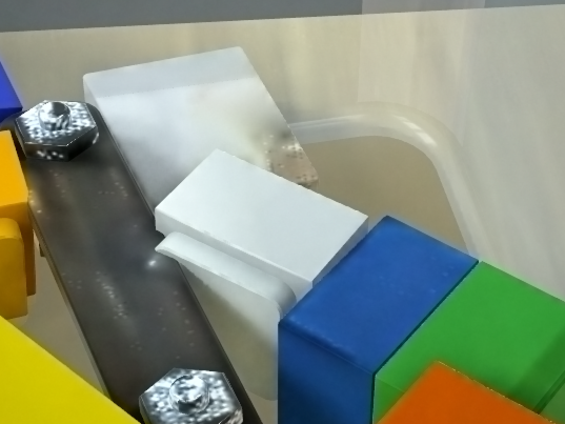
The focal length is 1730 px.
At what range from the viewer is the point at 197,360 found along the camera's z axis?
27.5 centimetres

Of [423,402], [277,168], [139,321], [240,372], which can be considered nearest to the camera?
[423,402]

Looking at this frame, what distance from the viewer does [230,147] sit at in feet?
1.11

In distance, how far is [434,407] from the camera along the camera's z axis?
9.93 inches

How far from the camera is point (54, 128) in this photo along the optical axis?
318 millimetres

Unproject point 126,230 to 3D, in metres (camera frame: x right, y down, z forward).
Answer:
(-0.027, 0.003, 0.301)

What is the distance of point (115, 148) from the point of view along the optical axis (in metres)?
0.32

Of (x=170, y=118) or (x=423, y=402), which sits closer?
(x=423, y=402)

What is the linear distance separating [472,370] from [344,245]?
35 mm

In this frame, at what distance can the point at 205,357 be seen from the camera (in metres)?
0.28

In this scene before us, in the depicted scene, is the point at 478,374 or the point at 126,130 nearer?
the point at 478,374

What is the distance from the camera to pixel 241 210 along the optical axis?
298mm

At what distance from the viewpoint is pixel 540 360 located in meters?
0.27

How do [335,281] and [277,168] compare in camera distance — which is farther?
[277,168]

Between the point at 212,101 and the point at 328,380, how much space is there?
8.7 centimetres

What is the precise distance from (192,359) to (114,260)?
2.9 centimetres

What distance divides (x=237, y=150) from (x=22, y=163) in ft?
0.14

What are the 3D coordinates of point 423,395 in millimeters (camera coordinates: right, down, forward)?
(21, 27, 254)

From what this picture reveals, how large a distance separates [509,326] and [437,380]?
0.03 m

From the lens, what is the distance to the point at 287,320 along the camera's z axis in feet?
0.92

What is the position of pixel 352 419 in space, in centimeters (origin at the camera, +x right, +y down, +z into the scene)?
(1.1, 3.4, 28.2)

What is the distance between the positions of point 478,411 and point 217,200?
69mm

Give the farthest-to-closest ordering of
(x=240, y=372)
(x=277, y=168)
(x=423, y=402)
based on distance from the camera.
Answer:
1. (x=277, y=168)
2. (x=240, y=372)
3. (x=423, y=402)
